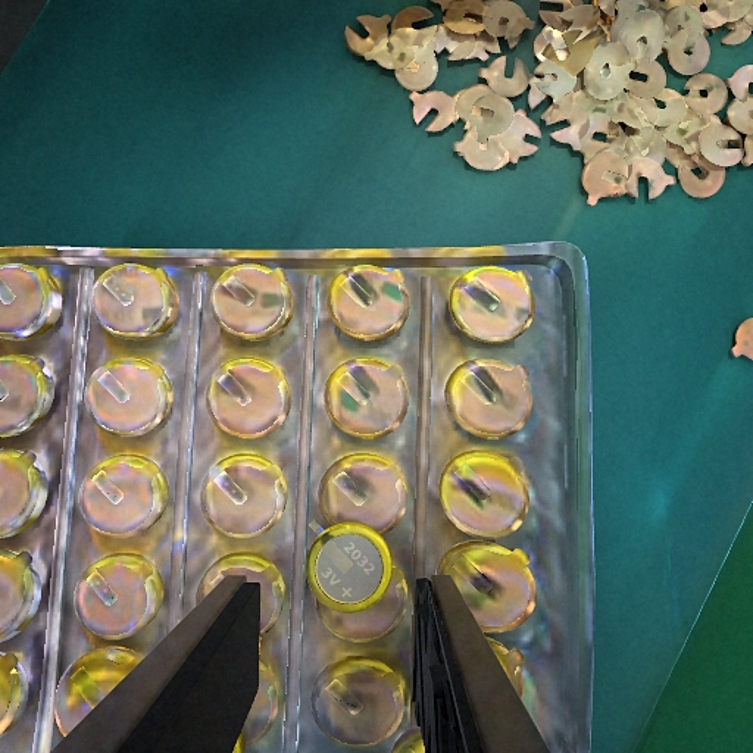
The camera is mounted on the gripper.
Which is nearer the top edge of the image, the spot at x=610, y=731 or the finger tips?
The finger tips

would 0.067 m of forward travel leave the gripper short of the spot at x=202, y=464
No

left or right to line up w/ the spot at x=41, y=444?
Left

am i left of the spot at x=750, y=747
Yes

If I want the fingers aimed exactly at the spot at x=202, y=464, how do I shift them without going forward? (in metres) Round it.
Left 0.04 m, up 0.03 m

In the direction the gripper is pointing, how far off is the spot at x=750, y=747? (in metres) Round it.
About 0.10 m

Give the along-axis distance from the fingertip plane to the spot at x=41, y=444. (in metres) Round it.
About 0.03 m

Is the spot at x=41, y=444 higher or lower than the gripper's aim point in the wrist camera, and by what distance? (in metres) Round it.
Up 0.03 m

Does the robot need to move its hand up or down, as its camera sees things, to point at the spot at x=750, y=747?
Down

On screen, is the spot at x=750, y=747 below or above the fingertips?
Below

